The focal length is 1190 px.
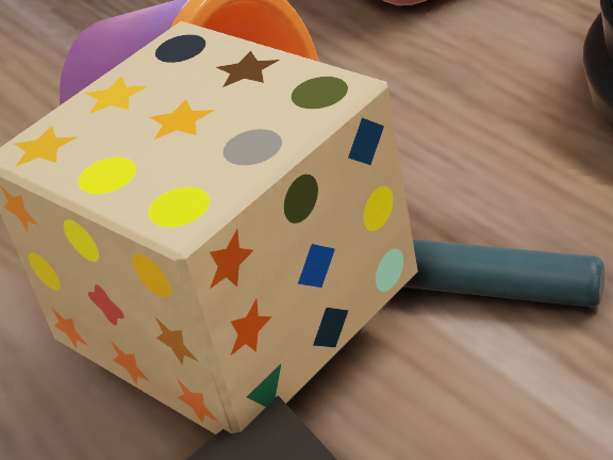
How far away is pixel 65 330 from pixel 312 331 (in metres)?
0.059

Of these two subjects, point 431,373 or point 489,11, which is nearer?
point 431,373

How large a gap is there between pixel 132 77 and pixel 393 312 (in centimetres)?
8.4

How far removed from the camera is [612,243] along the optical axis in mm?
291

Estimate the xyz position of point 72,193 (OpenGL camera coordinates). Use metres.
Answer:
(-0.045, 0.007, -0.229)

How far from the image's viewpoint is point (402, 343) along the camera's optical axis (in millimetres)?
278

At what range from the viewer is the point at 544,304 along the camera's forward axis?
0.280m

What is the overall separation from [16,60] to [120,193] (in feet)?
0.690

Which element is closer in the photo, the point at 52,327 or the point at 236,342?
the point at 236,342

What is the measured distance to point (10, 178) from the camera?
23.8 cm

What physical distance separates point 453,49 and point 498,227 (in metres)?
0.088

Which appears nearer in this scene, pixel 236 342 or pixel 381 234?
pixel 236 342

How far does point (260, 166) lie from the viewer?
22.5 cm

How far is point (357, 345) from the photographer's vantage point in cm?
28.0

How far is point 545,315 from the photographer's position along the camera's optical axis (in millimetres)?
277

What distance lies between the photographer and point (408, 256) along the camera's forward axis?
0.873ft

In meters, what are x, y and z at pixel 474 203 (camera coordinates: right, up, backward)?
(0.044, 0.007, -0.312)
